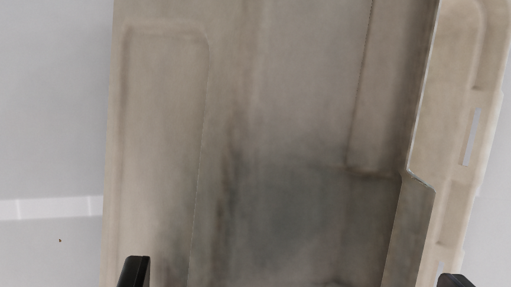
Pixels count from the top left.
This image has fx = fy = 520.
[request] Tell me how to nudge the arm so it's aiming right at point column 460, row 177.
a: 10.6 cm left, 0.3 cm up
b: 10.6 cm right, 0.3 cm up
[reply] b: 10.6 cm right, 0.3 cm up
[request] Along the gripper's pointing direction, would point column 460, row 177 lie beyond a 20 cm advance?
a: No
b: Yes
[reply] a: No
